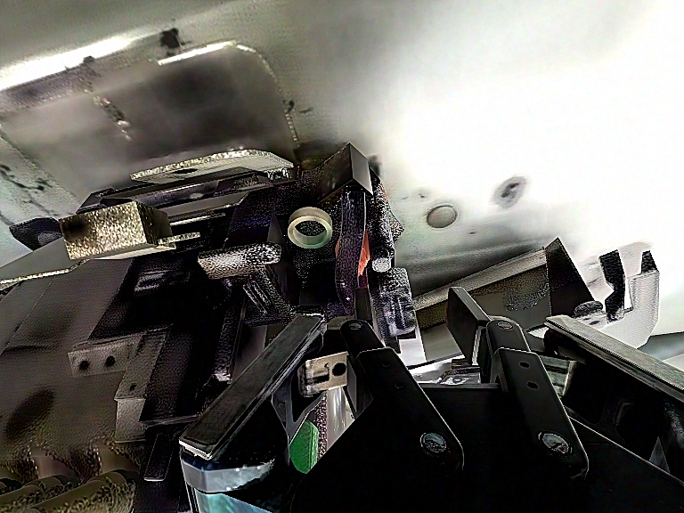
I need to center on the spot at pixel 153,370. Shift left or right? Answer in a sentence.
Relative to the end effector, the spot at pixel 153,370 falls on the left.
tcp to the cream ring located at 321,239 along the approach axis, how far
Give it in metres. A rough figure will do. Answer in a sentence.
To be level with the cream ring located at 321,239, the gripper must still advance 0.08 metres.
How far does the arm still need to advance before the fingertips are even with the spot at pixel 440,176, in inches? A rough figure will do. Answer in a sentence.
Depth-wise, along the approach, the spot at pixel 440,176 lies in front of the fingers by 5 inches.
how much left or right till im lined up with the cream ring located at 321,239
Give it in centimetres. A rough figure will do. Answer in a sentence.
The side-to-side move that centers the gripper on the cream ring located at 321,239 is 5 centimetres left.
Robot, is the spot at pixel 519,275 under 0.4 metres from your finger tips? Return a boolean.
true
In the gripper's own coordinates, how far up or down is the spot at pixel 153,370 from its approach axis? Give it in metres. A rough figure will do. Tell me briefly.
It's 0.05 metres down in the gripper's frame.
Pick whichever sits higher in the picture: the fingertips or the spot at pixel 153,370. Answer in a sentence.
The fingertips are higher in the picture.
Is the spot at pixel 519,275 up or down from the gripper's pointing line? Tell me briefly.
Move the gripper down.
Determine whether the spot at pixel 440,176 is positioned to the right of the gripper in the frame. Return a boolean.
true
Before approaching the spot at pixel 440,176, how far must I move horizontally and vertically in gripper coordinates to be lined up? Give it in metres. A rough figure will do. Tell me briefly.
Go 0.05 metres right and 0.06 metres up.
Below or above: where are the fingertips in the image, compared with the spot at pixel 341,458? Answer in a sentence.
The fingertips appear above the spot at pixel 341,458 in the image.
